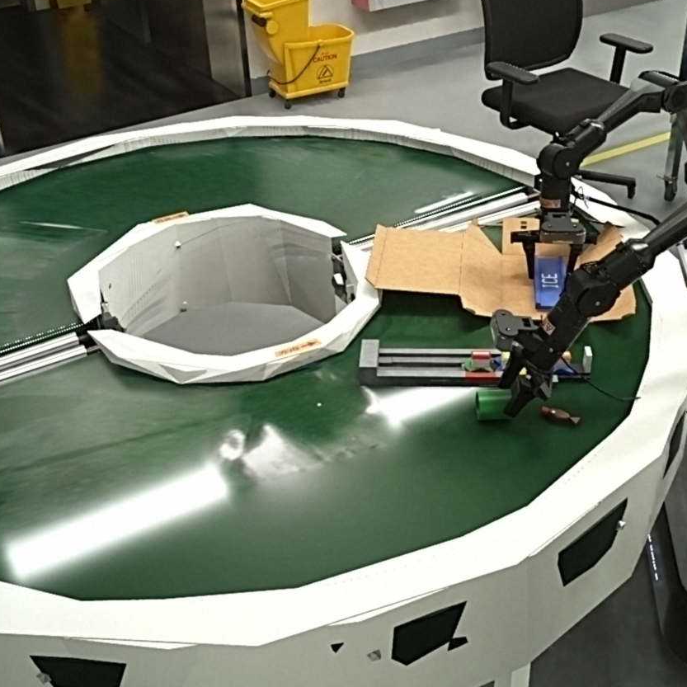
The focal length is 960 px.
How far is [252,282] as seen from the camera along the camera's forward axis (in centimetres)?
226.5

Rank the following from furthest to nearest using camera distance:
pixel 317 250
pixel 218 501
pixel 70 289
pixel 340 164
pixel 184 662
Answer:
pixel 340 164, pixel 317 250, pixel 70 289, pixel 218 501, pixel 184 662

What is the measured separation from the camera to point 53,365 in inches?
70.05

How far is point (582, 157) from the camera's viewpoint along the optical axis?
5.865 feet

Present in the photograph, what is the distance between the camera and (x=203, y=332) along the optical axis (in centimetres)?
333.4

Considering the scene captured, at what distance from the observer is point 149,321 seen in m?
2.204

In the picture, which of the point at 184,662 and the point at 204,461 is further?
the point at 204,461

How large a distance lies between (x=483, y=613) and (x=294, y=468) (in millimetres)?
372

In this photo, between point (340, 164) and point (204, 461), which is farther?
point (340, 164)

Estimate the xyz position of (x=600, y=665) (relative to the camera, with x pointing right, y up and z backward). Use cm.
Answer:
(56.9, -71.1, -212.9)

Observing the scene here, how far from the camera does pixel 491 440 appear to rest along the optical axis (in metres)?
1.526

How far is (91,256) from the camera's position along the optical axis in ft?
6.930

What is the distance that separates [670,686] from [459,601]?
41.97 inches

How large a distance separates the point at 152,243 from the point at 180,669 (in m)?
1.134

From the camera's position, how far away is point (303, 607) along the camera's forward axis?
121.5 centimetres

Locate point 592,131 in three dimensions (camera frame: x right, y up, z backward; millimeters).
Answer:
(465, 396, -1784)

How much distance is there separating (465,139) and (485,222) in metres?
0.393
